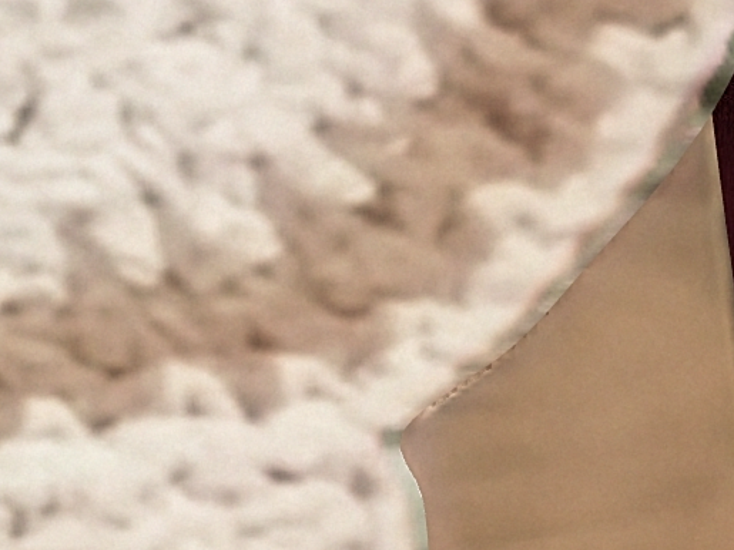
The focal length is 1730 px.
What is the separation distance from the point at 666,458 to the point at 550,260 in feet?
0.100

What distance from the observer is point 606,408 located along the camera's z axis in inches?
8.72

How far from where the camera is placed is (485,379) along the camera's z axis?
0.221 m

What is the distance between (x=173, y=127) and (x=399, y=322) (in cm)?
3.7

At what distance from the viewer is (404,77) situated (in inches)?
8.35

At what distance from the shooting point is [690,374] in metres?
0.221

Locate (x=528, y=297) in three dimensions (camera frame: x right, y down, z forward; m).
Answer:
(0.020, 0.003, 0.216)

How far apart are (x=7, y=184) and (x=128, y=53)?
0.022 m

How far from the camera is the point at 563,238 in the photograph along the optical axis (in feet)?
0.705

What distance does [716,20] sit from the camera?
21.1cm

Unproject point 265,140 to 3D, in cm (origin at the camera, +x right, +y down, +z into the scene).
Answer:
(-1.2, -1.7, 21.3)

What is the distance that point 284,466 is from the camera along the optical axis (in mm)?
219

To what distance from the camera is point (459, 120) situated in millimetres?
213

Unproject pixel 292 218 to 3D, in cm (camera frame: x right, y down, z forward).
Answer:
(-0.9, -0.7, 21.4)

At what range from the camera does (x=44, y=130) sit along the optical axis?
0.213 meters
